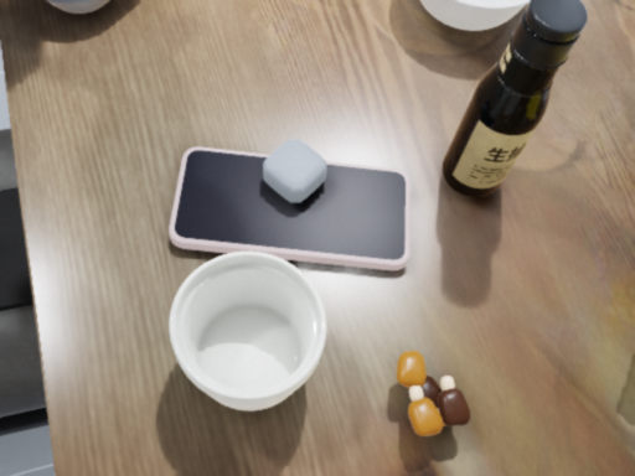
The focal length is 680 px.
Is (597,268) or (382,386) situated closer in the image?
(382,386)

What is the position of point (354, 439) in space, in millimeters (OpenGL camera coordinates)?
(22, -120, -403)

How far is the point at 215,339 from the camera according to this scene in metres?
0.416

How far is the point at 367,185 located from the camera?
1.533 ft

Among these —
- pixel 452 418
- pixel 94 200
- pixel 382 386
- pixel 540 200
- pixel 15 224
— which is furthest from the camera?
pixel 15 224

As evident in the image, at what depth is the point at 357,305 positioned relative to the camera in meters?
0.440

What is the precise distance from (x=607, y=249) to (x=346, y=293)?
0.620 ft

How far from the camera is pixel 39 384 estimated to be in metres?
0.937

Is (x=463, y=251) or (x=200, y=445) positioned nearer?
(x=200, y=445)

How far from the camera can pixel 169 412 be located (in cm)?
40.1

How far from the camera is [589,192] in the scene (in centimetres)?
49.4

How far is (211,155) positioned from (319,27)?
15.4 centimetres

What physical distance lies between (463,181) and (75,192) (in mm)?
266

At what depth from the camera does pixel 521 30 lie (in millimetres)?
358

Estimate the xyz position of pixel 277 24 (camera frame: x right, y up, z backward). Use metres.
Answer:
(-0.032, 0.171, -0.540)

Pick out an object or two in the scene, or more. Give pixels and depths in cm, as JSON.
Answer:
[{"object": "phone", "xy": [372, 198], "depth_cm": 46.3}, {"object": "dark sauce bottle", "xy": [514, 83], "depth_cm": 38.2}, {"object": "small rounded grey block", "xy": [283, 174], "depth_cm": 44.1}, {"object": "white round container", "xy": [279, 334], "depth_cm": 42.1}]

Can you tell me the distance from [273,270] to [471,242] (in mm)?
156

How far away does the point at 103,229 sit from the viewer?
1.473 feet
